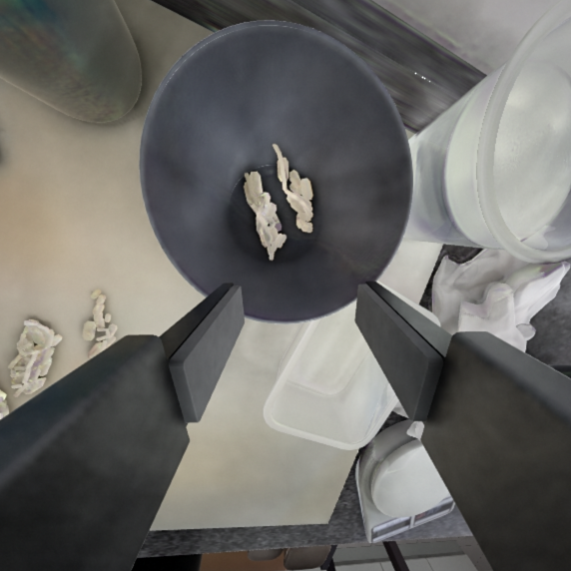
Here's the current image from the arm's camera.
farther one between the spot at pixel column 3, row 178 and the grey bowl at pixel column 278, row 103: the spot at pixel column 3, row 178
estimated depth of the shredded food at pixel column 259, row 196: 18 cm
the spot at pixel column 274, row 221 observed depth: 18 cm
